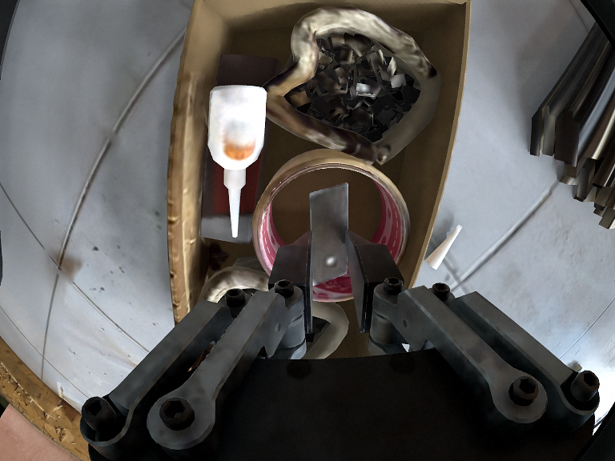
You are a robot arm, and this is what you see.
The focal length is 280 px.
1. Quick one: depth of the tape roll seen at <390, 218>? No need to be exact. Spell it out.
seven inches
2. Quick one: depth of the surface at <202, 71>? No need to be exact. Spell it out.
five inches
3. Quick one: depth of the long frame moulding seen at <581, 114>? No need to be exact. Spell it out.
four inches
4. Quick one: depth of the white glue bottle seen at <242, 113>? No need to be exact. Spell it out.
five inches
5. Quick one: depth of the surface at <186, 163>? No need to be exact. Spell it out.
five inches
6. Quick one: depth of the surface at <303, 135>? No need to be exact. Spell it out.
five inches
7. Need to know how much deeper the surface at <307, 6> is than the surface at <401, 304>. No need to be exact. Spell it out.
two inches
